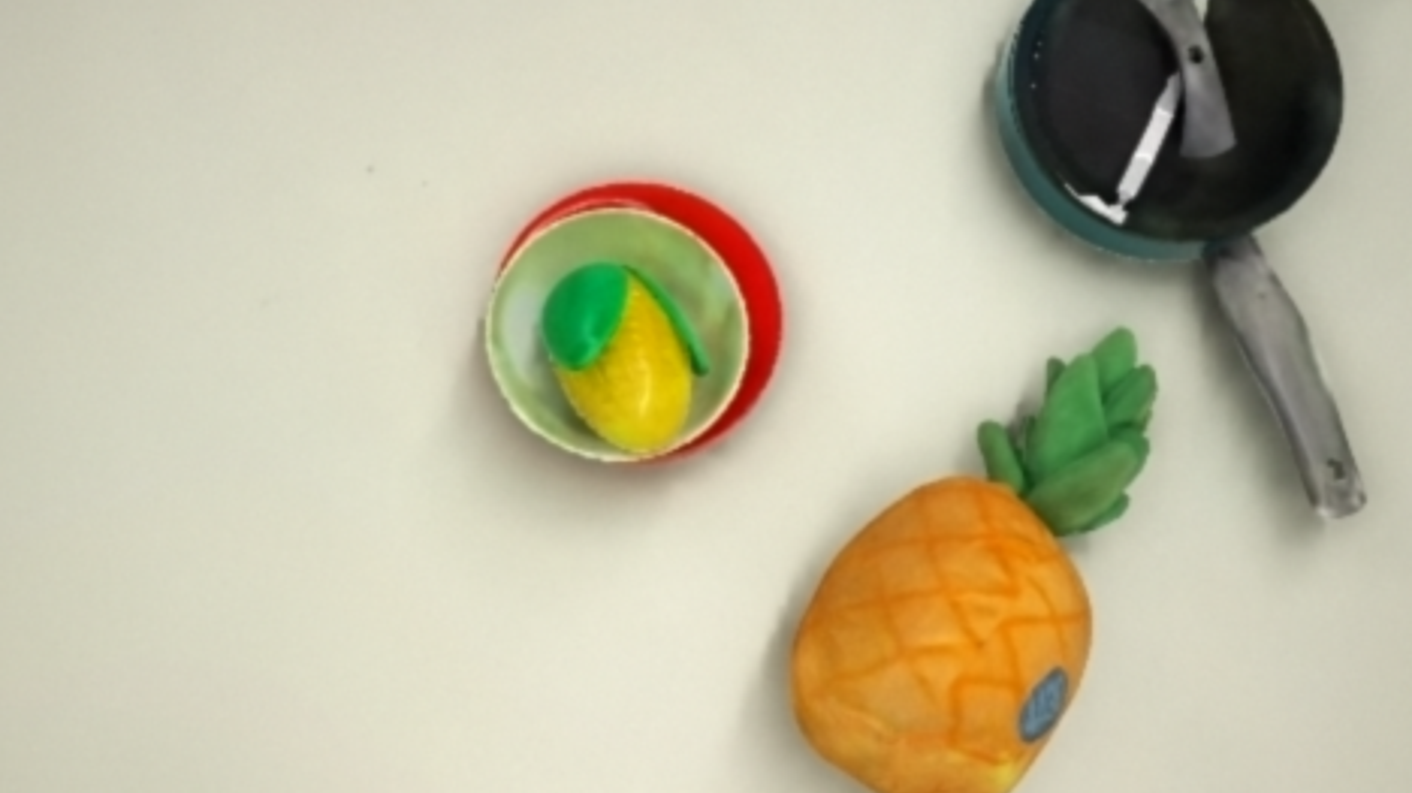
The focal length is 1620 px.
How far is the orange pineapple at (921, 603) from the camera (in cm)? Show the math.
Actual size: about 8.1 cm
Edge pixels: (827, 569), (1086, 665)
Size in the image = sqrt((1086 - 827)^2 + (665 - 569)^2) = 276 px
Depth = focal length * actual size / size in the image = 1620 * 8.1 / 276 = 47.5 cm
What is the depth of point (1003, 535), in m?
0.470
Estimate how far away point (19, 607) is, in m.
0.519
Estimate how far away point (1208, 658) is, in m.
0.540
